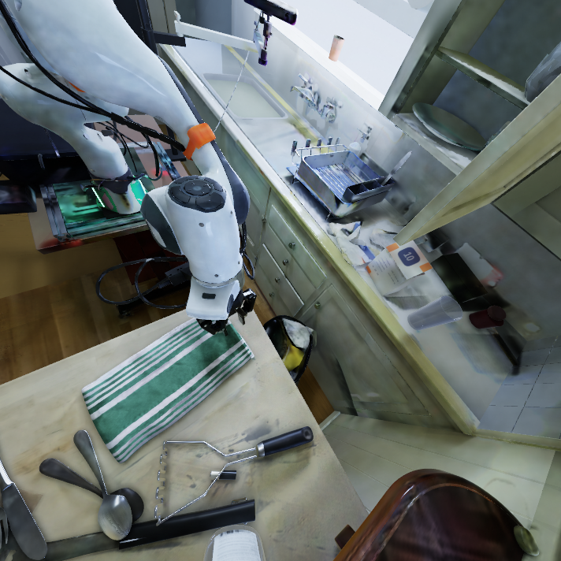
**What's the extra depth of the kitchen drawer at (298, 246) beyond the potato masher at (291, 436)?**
Looks like 51.2 cm.

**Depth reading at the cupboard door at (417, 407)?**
It's 68.3 cm away.

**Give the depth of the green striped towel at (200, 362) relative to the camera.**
The depth is 48.1 cm.

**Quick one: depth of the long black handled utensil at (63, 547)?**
About 31.1 cm from the camera.

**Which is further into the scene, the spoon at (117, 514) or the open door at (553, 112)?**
The farther one is the spoon.

